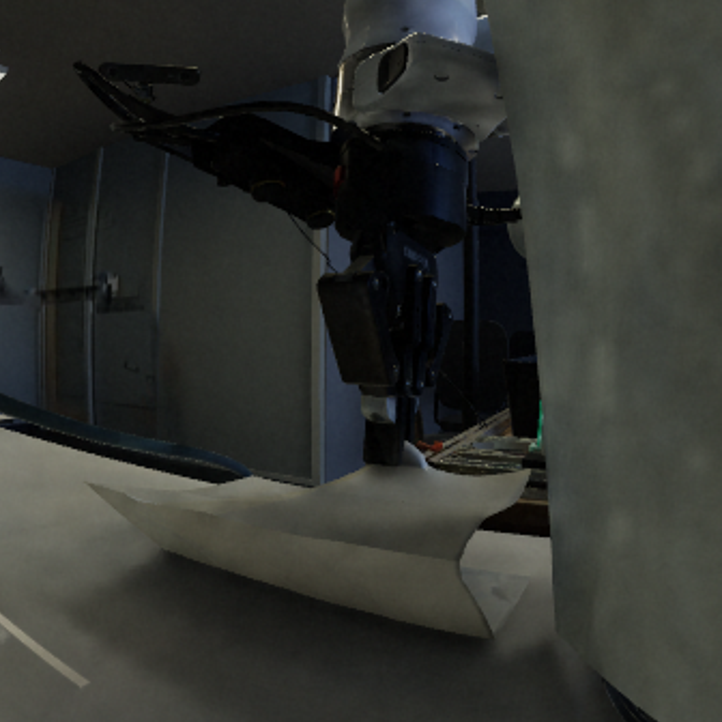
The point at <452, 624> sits 0.178 meters from the camera.
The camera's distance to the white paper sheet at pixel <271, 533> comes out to 0.170 meters.
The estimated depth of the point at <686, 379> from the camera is 0.100 meters.
